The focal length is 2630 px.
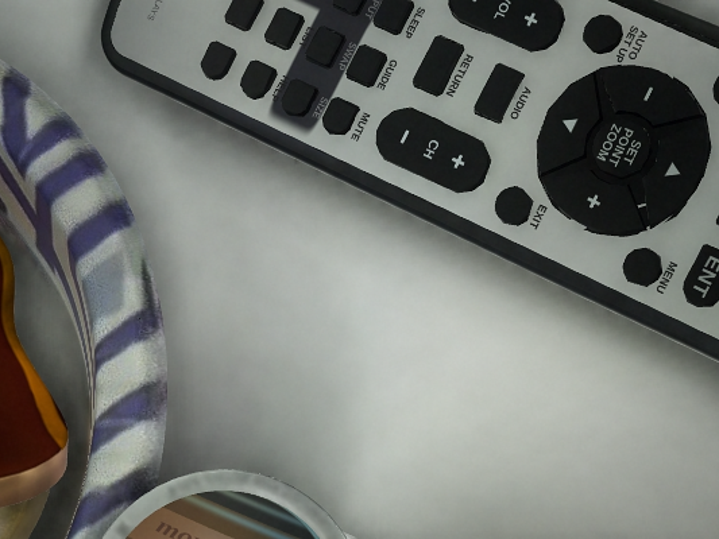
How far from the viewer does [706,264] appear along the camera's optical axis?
43.6cm

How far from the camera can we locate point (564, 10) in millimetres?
454

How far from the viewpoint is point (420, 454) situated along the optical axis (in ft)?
1.533

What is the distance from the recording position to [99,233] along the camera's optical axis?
17.82 inches

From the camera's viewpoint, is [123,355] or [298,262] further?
[298,262]

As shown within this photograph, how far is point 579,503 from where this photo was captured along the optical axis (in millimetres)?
457

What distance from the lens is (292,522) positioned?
16.67 inches

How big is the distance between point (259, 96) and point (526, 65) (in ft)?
0.159

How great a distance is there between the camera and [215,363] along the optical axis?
1.582 feet

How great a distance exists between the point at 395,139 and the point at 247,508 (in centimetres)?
7.3

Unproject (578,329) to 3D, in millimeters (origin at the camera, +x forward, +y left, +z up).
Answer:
(463, -39, -11)

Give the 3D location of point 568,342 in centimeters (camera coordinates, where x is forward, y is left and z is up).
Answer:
(46.3, -3.7, -1.3)

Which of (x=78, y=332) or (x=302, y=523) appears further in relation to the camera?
(x=78, y=332)

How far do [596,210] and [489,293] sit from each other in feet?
0.112

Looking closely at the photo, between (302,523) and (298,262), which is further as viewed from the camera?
(298,262)

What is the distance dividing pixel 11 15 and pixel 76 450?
0.088 meters

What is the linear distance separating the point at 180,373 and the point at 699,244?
10.3 cm

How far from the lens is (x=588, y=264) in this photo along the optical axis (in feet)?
1.454

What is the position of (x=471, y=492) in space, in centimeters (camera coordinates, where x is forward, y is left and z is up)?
(46.3, -2.0, -3.9)

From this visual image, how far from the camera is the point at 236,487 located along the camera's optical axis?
428 millimetres

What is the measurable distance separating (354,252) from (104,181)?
0.164 ft
